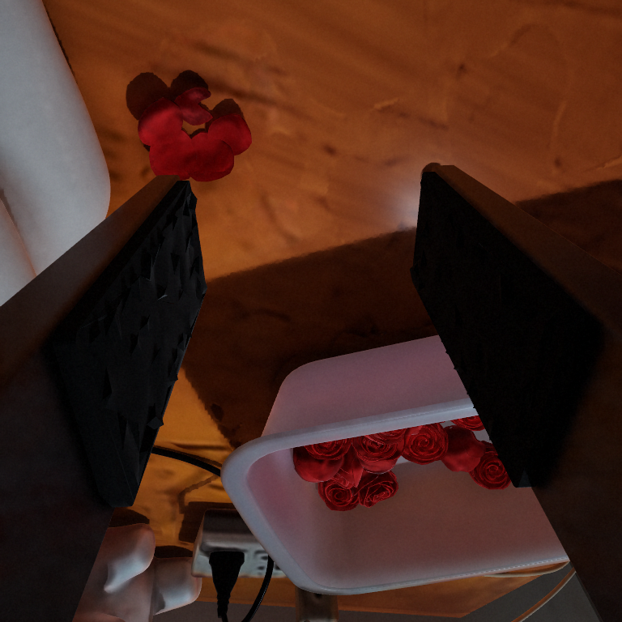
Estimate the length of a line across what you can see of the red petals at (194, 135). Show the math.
Real size ≈ 3.9 cm
Edges: (149, 154), (242, 117)
Size in the image = √((242 − 149)² + (154 − 117)²) = 100 px
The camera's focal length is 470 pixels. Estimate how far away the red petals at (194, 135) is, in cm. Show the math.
Depth = focal length × real size ÷ size in the image = 470 × 3.9 ÷ 100 = 18.3 cm
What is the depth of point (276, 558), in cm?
29.7
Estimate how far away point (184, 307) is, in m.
0.074
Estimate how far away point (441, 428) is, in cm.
31.7
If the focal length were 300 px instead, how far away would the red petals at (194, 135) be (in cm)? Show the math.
Depth = focal length × real size ÷ size in the image = 300 × 3.9 ÷ 100 = 11.7 cm
